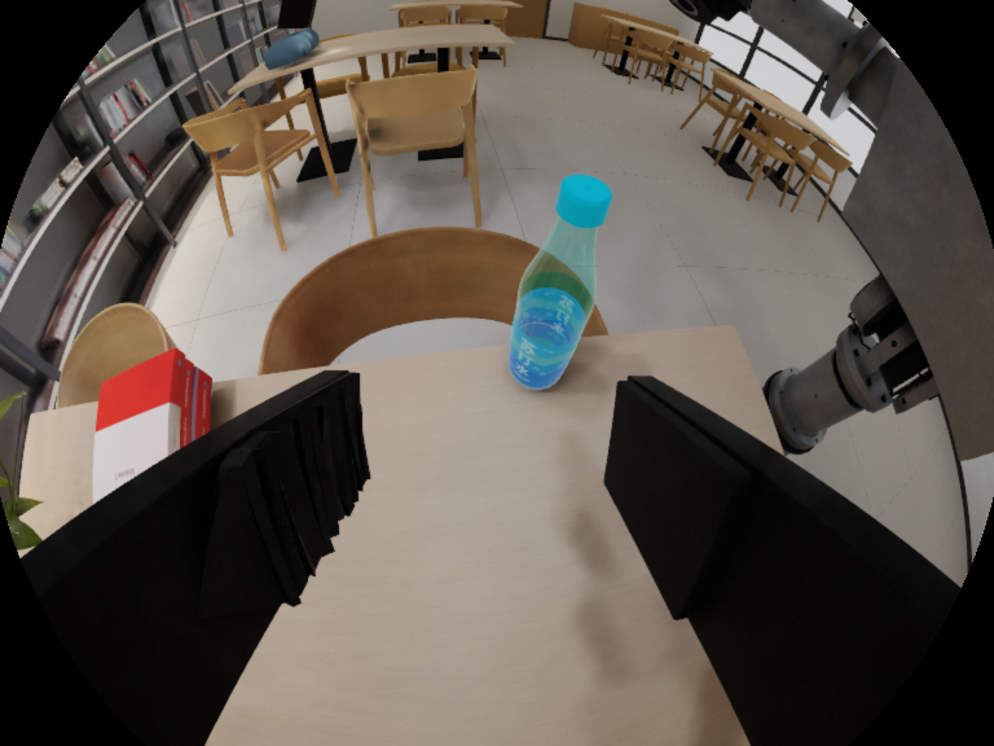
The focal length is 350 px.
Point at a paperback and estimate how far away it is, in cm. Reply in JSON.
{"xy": [187, 394], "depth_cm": 26.9}
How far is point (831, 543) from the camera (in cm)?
1.9
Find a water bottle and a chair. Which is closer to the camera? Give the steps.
Water bottle: at (555, 290), depth ≈ 22.4 cm
Chair: at (374, 272), depth ≈ 49.2 cm
Comparison: 22.4 < 49.2
Closer: water bottle
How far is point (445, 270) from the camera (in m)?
0.522
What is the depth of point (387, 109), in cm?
92.0
